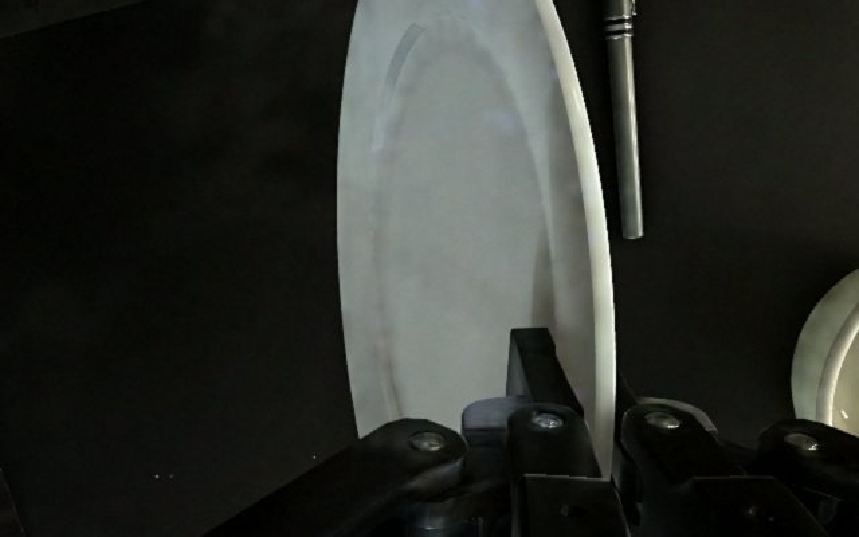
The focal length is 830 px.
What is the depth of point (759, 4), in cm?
35.8
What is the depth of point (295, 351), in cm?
35.7
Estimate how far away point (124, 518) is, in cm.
36.0
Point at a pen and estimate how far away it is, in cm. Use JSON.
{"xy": [628, 128], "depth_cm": 34.9}
